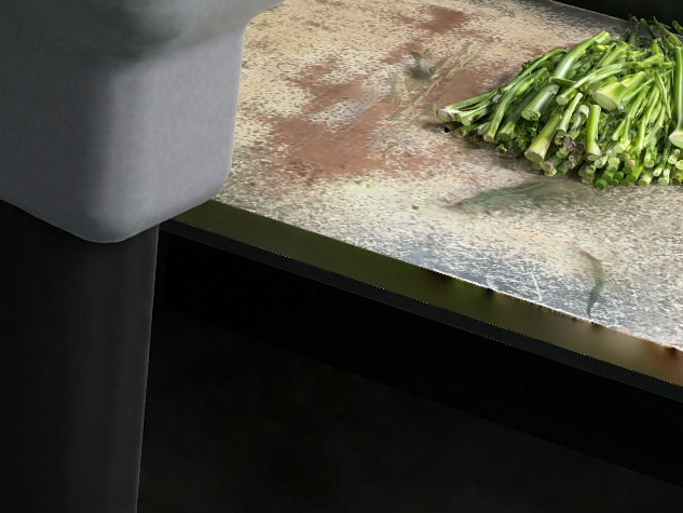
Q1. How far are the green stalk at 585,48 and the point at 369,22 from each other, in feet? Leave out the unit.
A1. 0.8

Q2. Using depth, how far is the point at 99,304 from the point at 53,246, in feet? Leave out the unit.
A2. 0.2

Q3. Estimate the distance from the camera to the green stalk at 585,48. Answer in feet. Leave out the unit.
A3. 6.6

